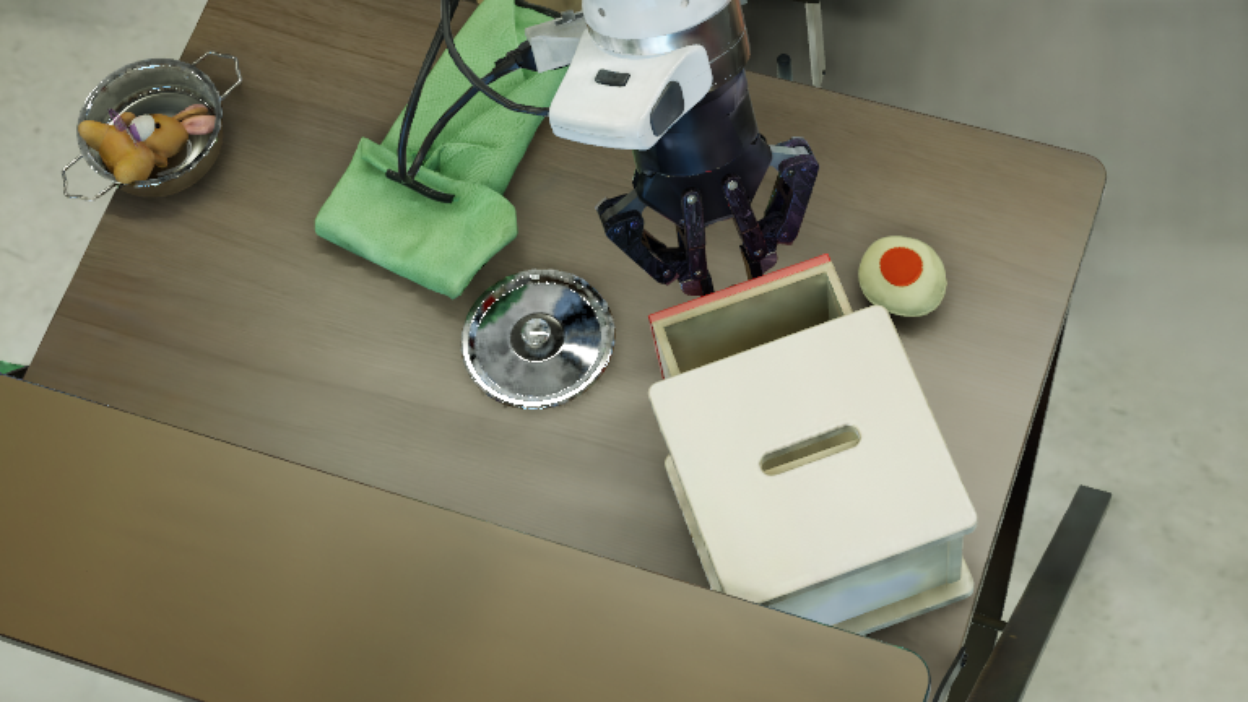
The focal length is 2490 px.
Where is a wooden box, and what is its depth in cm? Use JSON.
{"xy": [801, 390], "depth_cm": 143.5}
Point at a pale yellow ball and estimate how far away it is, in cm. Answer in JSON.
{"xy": [901, 270], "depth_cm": 154.6}
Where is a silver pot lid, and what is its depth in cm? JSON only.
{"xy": [514, 338], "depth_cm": 158.7}
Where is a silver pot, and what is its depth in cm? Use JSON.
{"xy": [142, 88], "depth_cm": 169.7}
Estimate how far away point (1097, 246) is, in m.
2.369
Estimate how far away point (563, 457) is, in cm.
155.2
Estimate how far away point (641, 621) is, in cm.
136.4
